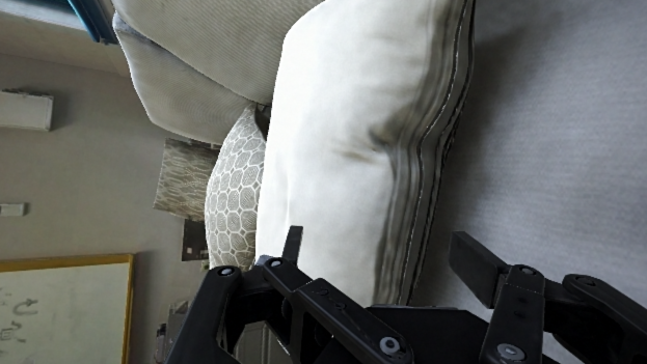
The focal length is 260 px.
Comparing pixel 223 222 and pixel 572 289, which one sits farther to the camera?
pixel 223 222

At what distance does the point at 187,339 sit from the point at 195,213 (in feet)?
5.136

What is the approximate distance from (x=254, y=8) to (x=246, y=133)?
0.288 meters

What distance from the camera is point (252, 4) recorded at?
38.2 centimetres

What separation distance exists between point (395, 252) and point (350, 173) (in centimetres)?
6.5

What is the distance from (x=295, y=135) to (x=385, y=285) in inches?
5.60

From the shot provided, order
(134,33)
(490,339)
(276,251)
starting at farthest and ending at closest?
(134,33) → (276,251) → (490,339)

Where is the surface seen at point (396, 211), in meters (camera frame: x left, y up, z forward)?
(-0.050, -0.020, 0.189)

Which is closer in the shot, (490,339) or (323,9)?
(490,339)

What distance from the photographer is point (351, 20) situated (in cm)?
18.7

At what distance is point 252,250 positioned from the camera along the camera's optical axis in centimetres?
54.1

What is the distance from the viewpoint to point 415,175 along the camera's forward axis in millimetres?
192

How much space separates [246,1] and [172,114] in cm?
88.7

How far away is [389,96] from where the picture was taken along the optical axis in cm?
17.7

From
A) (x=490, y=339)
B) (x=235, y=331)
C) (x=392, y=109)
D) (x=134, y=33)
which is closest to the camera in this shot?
(x=490, y=339)

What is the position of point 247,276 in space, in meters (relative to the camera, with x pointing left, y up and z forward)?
(0.031, -0.038, 0.106)

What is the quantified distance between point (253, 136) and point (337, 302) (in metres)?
0.571

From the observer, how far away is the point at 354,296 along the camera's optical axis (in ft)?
0.662

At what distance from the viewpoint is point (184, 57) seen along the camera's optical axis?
0.639 metres

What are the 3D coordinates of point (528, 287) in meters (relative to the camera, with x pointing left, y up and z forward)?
(-0.073, -0.038, 0.101)

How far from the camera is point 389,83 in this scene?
6.87 inches

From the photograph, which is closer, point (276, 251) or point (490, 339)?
point (490, 339)

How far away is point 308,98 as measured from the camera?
0.715ft
